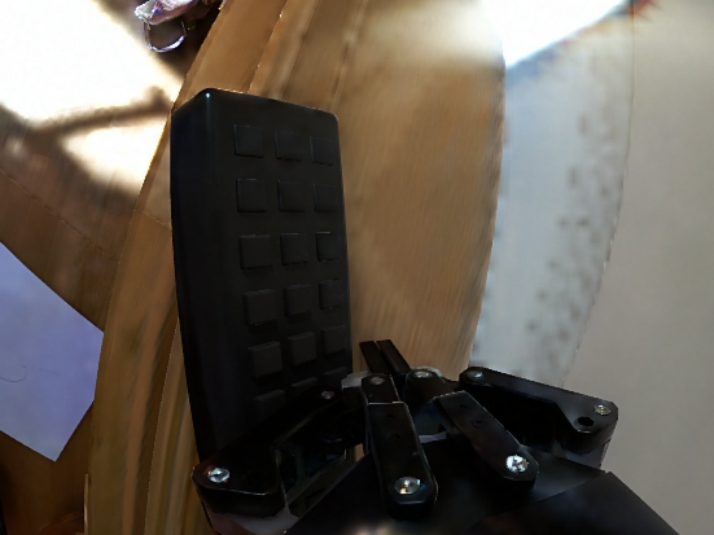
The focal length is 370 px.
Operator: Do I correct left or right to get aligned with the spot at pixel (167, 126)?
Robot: left
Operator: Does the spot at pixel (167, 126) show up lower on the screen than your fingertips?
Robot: no
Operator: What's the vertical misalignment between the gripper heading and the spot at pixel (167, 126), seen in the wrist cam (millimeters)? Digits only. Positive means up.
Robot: 115
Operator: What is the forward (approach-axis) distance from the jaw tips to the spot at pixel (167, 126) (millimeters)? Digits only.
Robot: 28
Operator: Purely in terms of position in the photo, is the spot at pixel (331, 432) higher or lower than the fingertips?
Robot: lower
